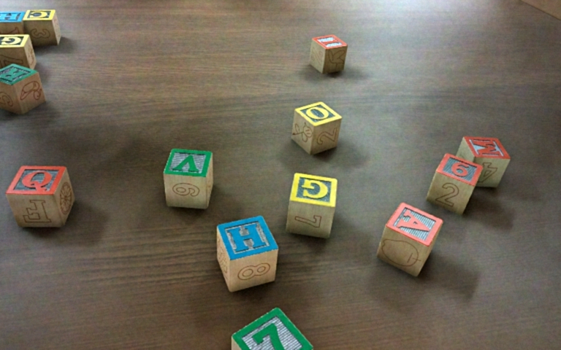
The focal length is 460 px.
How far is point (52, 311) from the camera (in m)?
0.26
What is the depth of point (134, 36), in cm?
55.2
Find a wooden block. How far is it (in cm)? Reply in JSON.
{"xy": [307, 213], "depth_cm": 30.8}
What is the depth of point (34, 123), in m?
0.40
